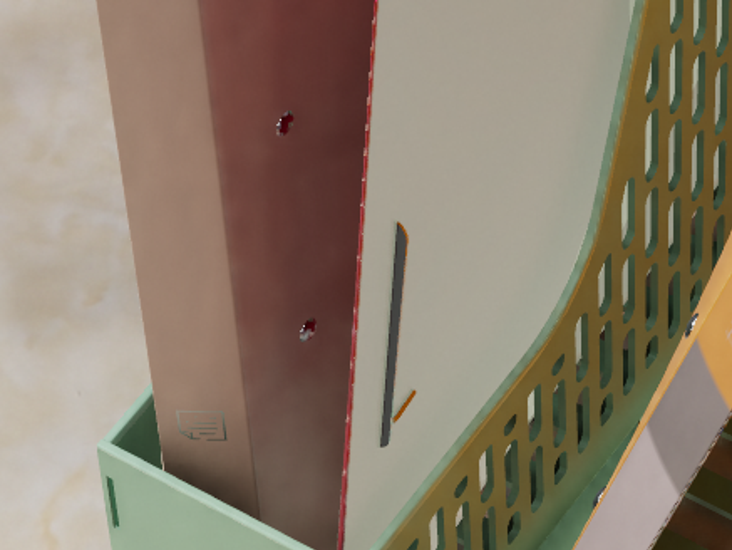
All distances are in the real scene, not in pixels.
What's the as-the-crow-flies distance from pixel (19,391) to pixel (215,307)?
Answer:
Estimated: 19.1 centimeters.
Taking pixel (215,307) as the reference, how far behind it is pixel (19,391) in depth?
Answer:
About 17.9 centimeters further away.
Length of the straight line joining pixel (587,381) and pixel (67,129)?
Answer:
Best guess: 21.5 centimeters.
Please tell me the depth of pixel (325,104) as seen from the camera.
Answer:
Pixel (325,104) sits about 117.2 centimeters away.
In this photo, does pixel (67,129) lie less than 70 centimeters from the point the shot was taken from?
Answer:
no
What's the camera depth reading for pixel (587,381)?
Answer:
Roughly 128.3 centimeters from the viewpoint.
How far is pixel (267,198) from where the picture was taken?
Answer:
Depth: 116.5 centimeters.
